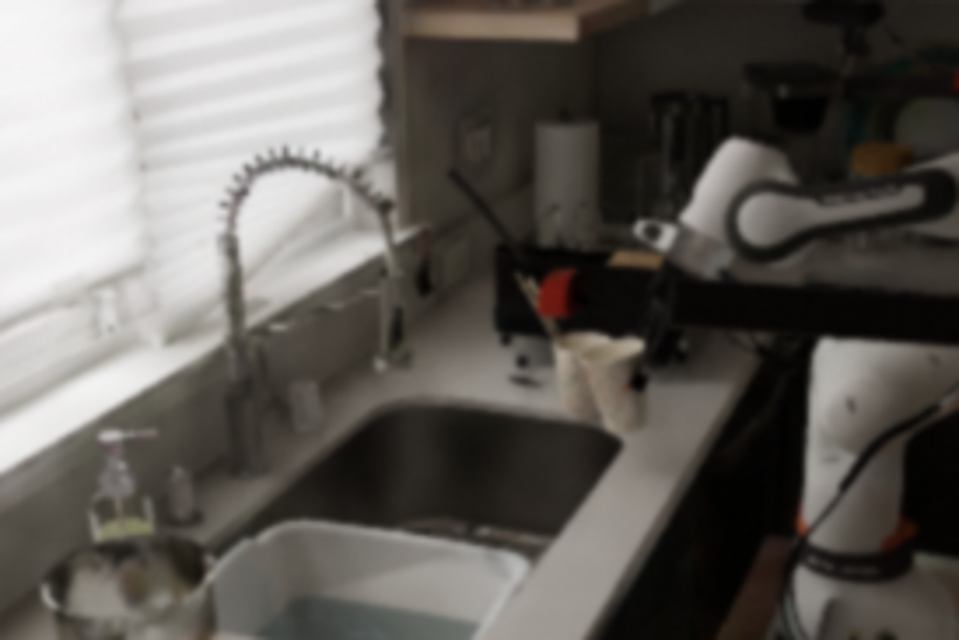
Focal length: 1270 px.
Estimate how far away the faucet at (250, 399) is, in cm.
176.2
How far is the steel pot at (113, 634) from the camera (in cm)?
120.8
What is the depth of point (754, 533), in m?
2.52
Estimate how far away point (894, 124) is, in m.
2.92
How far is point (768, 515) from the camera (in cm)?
276.6
